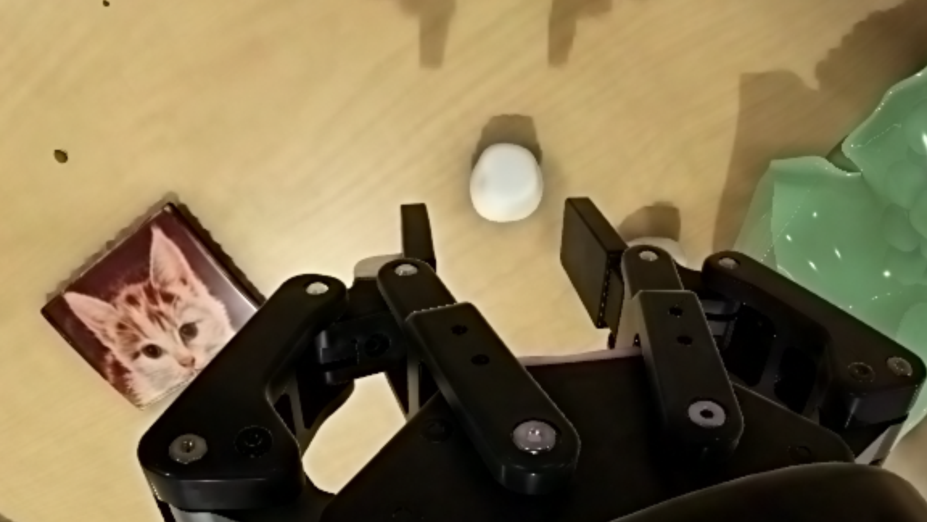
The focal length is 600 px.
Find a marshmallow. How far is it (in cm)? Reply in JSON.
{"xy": [517, 178], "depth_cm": 21.6}
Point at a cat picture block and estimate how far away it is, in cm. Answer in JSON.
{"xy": [168, 271], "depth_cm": 24.5}
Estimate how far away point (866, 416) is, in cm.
7.5
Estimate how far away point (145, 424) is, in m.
0.29
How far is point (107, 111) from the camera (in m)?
0.23
